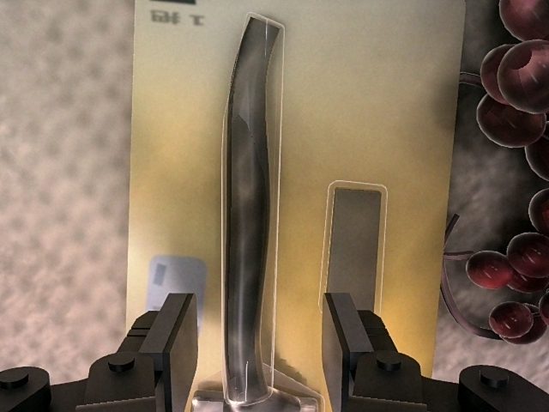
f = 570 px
What's the depth to pixel (354, 181)?
Options: 6.4 inches | 12.4 inches
Answer: 6.4 inches
Not the pixel distance, the real one: how far is pixel (455, 375) from pixel (354, 181)?
Options: 5.7 inches | 11.0 inches | 21.3 inches | 2.9 inches
Answer: 2.9 inches
At what distance from the camera does pixel (455, 375) appear?
Options: 13.6 inches | 3.9 inches | 7.3 inches | 25.3 inches
Answer: 7.3 inches
